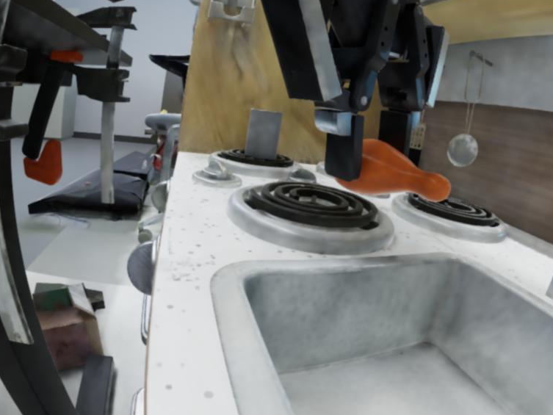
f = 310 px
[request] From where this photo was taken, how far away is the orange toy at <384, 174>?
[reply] 0.155 metres
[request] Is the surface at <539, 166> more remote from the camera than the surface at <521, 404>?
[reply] Yes
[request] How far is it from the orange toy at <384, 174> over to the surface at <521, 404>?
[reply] 0.170 metres
